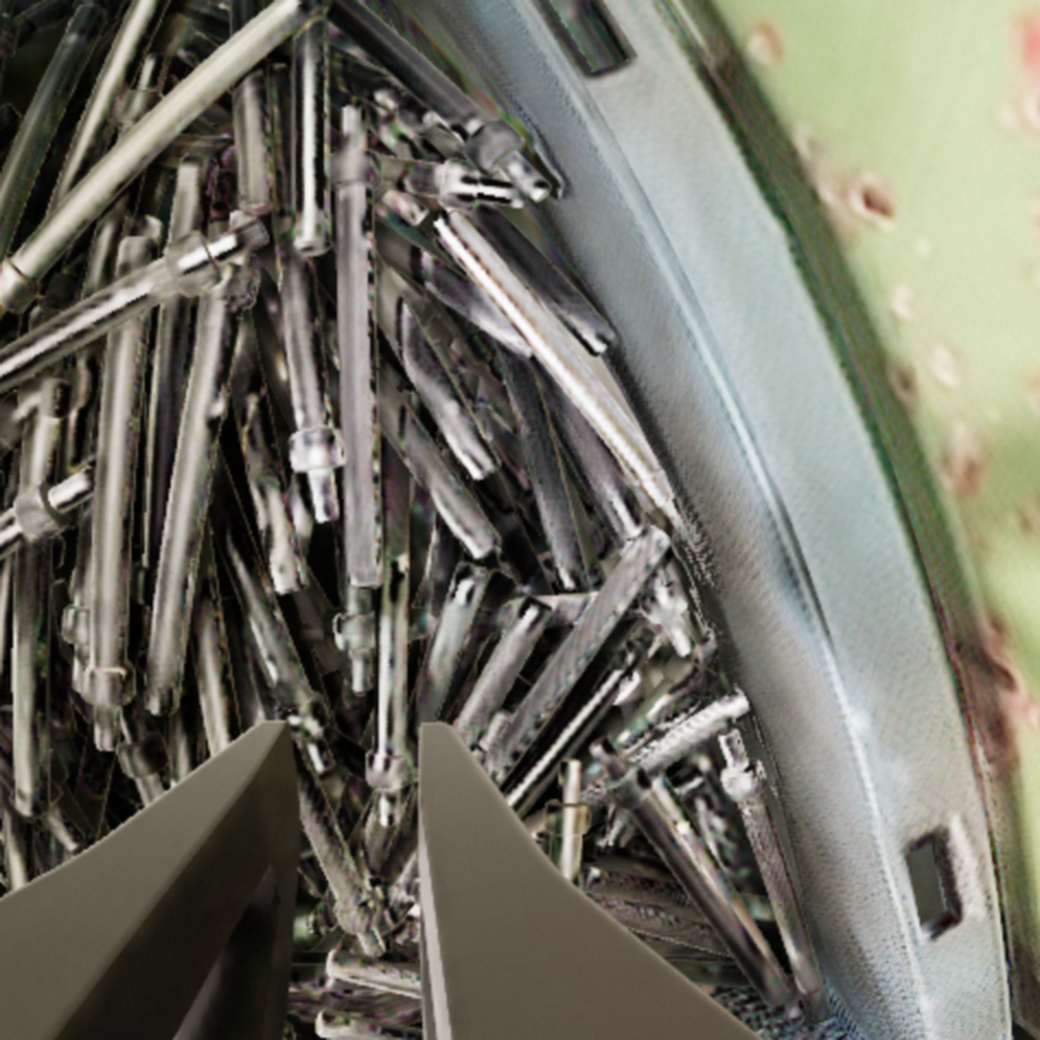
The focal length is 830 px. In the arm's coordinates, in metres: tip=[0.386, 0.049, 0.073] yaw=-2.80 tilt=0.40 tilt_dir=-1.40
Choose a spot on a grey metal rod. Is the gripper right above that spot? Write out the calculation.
Grey metal rod: pixel (364, 458)
Where the gripper would land: (361, 662)
Gap right in the image ≈ 0.001 m
Gap up in the image ≈ 0.035 m
Image right, in the arm's axes = (cos(yaw), sin(yaw)) = (cos(-2.80), sin(-2.80)) = (-0.942, -0.335)
Image up, in the arm's axes = (-sin(yaw), cos(yaw)) = (0.335, -0.942)
Move = gap right * image right + gap up * image up = 0.001 * (-0.942, -0.335) + 0.035 * (0.335, -0.942) = (0.011, -0.033) m
New position = tip + move = (0.386, 0.049) + (0.011, -0.033) = (0.397, 0.016) m
Distance to move = sqrt(0.011^2 + (-0.033)^2) = 0.035 m
Lined up (within 0.02 m)? 0.035 >= 0.02, so no
